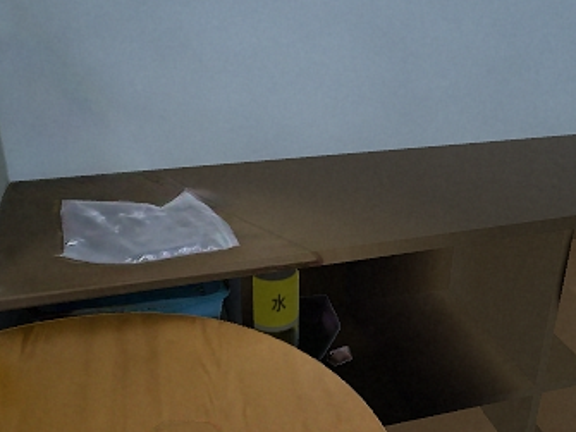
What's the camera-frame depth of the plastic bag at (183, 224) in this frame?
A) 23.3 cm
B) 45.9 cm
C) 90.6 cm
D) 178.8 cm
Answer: C)
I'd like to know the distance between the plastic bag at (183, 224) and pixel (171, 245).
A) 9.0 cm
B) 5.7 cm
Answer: B)
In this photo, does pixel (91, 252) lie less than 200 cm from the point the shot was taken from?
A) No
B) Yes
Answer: B)
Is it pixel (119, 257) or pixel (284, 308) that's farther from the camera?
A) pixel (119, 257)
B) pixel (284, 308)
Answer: B)
